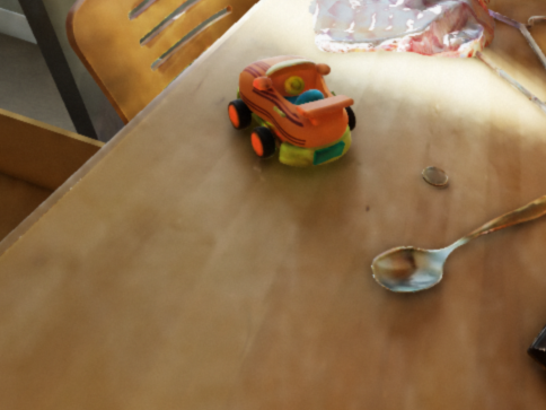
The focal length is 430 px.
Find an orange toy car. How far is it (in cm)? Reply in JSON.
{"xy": [299, 83], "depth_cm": 38.2}
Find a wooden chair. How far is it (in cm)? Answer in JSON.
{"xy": [116, 38], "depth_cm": 51.5}
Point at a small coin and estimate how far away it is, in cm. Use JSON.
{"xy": [437, 176], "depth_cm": 39.7}
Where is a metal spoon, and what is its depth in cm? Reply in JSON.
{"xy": [424, 269], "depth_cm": 32.3}
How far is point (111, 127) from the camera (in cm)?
96.4
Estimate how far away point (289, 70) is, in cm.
37.8
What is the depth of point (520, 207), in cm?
38.4
